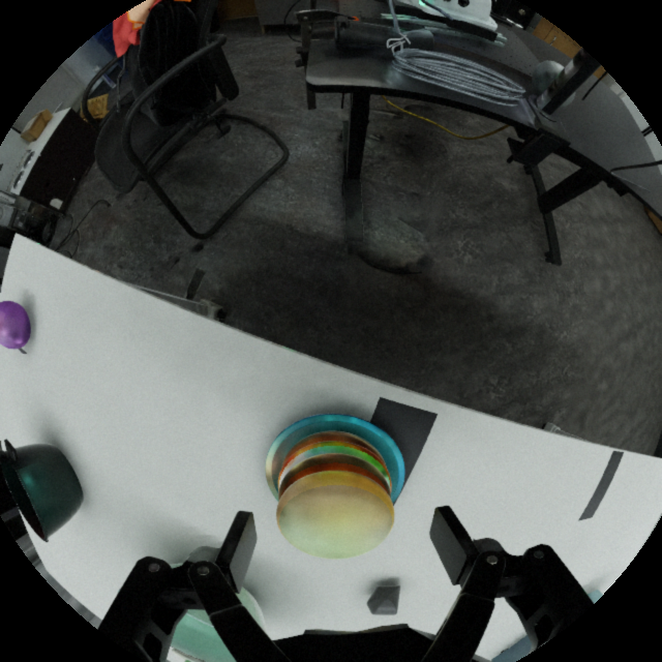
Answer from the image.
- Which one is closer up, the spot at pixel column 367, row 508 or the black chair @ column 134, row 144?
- The spot at pixel column 367, row 508
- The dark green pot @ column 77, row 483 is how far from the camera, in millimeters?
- Roughly 167 millimeters
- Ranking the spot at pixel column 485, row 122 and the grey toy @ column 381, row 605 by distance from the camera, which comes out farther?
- The spot at pixel column 485, row 122
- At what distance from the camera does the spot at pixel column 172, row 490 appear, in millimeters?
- Roughly 174 millimeters
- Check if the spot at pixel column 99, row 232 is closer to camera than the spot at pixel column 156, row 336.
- No
